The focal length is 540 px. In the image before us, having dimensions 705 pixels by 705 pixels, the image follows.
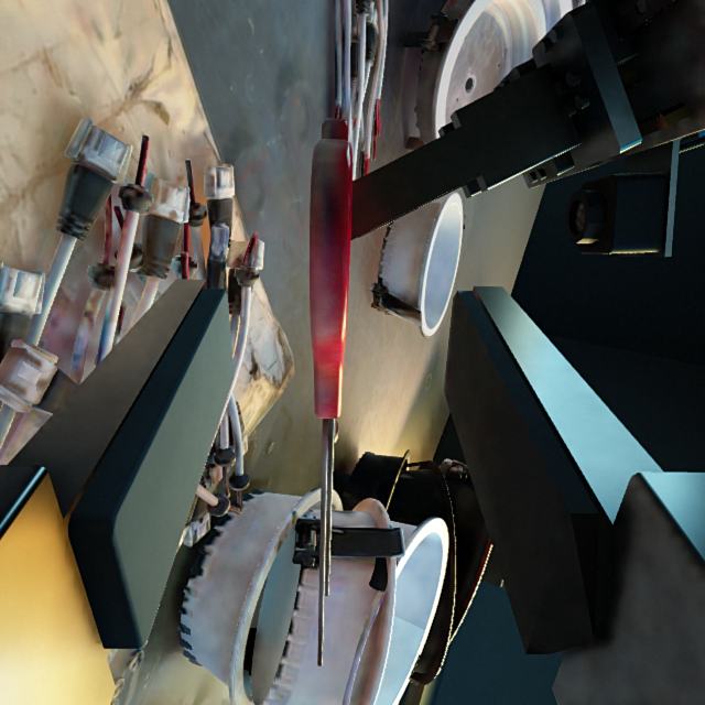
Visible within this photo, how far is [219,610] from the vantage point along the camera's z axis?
0.257 metres

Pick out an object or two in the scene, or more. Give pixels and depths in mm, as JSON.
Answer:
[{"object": "red handled scissors", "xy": [332, 274], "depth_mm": 97}, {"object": "white wire", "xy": [101, 148], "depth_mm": 157}, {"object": "white round container", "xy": [424, 238], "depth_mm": 418}]

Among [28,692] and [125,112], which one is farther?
[125,112]

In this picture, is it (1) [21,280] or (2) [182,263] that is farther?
(2) [182,263]

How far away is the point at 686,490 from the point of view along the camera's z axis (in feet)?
0.108

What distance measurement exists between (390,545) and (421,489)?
0.176 metres

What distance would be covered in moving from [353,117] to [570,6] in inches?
9.89

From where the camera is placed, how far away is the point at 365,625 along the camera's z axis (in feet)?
0.789

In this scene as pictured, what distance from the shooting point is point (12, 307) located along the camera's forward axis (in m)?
0.144

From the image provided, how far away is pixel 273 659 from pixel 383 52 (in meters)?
0.349

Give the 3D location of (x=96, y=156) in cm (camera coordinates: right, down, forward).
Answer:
(-7.5, -5.7, 15.6)

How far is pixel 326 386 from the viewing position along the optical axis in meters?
0.137

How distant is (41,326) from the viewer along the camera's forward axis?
0.512ft

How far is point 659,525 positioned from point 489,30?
0.473 m

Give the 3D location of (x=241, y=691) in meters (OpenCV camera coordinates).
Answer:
(-0.052, 0.160, 0.253)

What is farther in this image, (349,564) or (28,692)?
(349,564)

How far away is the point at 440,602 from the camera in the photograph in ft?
1.247

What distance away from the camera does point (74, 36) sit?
15.2cm
